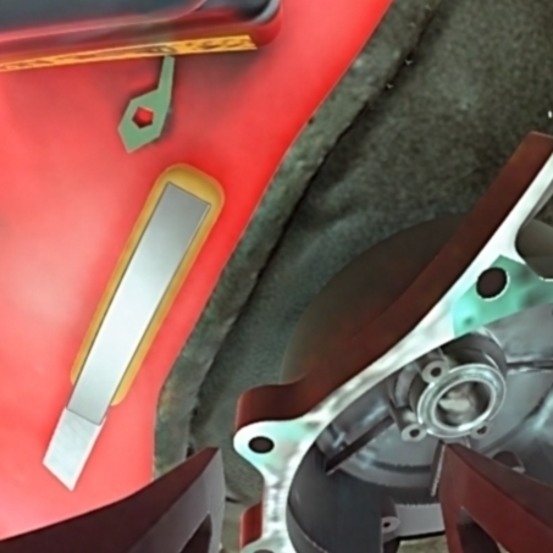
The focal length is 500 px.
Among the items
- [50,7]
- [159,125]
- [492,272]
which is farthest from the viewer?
[159,125]

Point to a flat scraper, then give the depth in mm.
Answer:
(159, 260), 171 mm

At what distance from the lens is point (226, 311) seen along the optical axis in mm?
180

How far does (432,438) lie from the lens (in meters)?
0.213

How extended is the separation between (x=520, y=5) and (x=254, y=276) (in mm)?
136

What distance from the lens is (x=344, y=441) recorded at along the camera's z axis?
0.686 ft

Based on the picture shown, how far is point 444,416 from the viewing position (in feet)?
0.616

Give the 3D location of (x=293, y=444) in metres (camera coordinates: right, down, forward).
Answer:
(0.004, 0.043, 0.124)

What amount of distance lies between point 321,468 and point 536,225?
0.414 feet

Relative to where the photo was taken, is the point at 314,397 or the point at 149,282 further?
the point at 149,282

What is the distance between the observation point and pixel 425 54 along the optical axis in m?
0.150

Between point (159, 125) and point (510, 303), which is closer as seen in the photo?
point (510, 303)

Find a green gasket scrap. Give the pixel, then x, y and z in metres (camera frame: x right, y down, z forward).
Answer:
(136, 140), at (-0.050, -0.046, 0.168)

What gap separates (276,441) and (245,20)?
10.7 cm

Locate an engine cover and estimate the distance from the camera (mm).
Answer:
(464,354), 179 mm

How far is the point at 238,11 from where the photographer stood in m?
0.109

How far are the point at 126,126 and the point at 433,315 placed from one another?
12.1cm

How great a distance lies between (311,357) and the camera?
0.146 m

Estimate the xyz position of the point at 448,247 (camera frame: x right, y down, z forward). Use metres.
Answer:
(0.042, -0.006, 0.118)

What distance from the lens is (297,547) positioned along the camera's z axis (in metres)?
0.148
